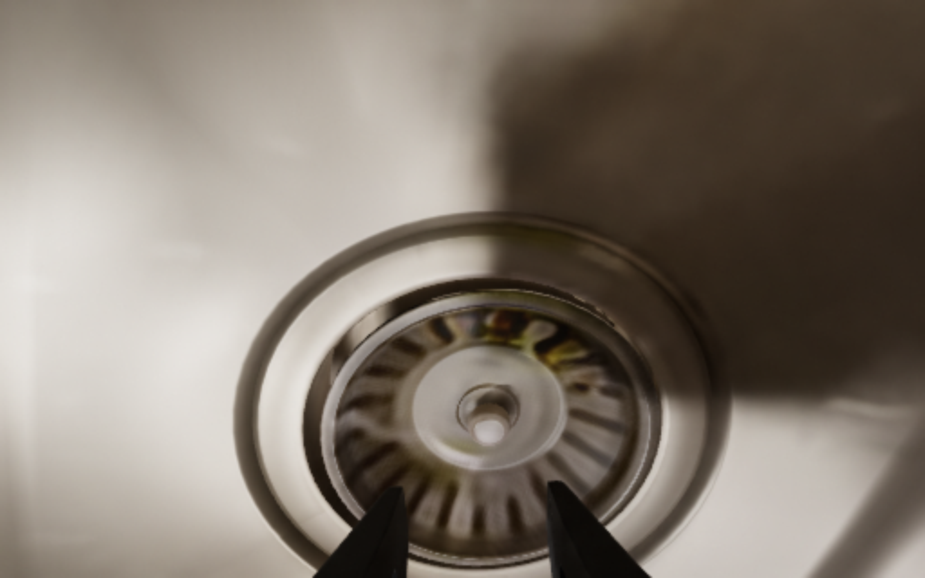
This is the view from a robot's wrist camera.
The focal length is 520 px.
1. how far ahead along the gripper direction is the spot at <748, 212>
about 17 millimetres
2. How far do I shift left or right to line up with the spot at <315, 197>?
30 millimetres left
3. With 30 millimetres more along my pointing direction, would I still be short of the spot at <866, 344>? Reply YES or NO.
NO
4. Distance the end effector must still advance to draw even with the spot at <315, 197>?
about 16 millimetres
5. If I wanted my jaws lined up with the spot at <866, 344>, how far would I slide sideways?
81 millimetres right
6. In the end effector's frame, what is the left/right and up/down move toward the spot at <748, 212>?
51 millimetres right / 56 millimetres up
